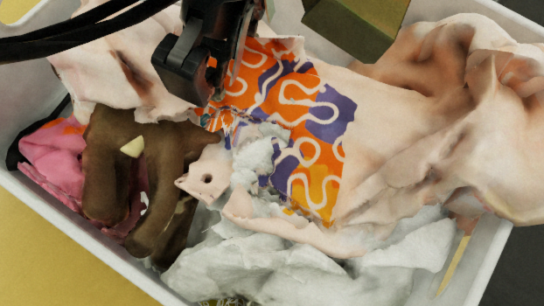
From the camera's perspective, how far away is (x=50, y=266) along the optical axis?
0.391 meters

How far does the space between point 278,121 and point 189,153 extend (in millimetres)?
84

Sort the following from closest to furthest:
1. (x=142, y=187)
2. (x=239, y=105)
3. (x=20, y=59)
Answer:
(x=20, y=59) → (x=239, y=105) → (x=142, y=187)

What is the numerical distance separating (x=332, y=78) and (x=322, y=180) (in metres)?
0.080

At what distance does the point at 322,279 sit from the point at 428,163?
111mm

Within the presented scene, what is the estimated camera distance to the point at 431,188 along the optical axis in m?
0.280

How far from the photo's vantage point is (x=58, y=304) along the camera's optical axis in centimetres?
38.0

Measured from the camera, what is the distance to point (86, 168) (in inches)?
14.49

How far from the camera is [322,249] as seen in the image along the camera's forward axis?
1.069 ft

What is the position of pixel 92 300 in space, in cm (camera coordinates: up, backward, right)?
(-12.0, -38.4, -14.7)

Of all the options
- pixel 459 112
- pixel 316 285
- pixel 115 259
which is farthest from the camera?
pixel 316 285

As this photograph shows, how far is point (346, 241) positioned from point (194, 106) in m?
0.149

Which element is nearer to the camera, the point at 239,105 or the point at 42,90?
the point at 239,105

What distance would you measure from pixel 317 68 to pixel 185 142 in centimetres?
11.8

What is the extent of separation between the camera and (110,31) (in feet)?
0.435

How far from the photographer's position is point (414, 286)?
1.130ft

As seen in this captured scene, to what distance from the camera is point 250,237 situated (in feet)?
1.092

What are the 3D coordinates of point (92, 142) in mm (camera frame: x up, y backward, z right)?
(9, -367, -141)

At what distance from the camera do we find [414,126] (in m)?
0.315

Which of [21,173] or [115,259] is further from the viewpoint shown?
[21,173]

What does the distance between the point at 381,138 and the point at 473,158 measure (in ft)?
0.227

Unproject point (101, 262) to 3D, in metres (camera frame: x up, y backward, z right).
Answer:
(-0.093, -0.396, -0.144)
